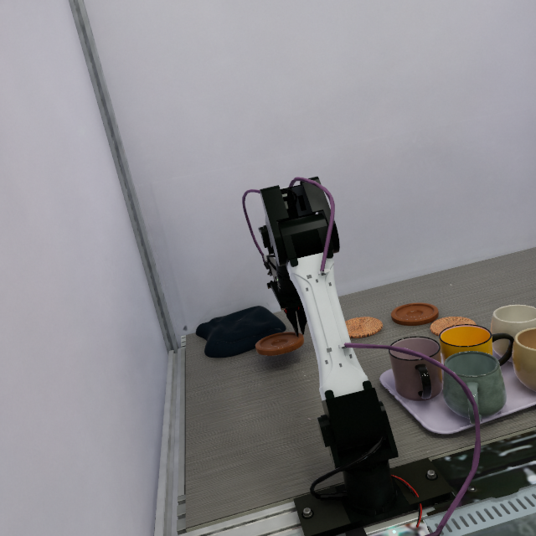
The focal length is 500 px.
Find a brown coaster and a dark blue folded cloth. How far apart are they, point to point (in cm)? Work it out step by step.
Brown coaster: at (270, 347), depth ≈ 107.1 cm
Dark blue folded cloth: at (235, 338), depth ≈ 121.4 cm
Offset in the image plane ≈ 8.5 cm
Depth offset = 121.4 − 107.1 = 14.3 cm
Total distance = √(offset in the image plane² + depth offset²) = √(8.5² + 14.3²) = 16.6 cm
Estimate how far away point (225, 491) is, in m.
0.75
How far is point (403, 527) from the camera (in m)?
0.63
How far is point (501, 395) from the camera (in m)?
0.76
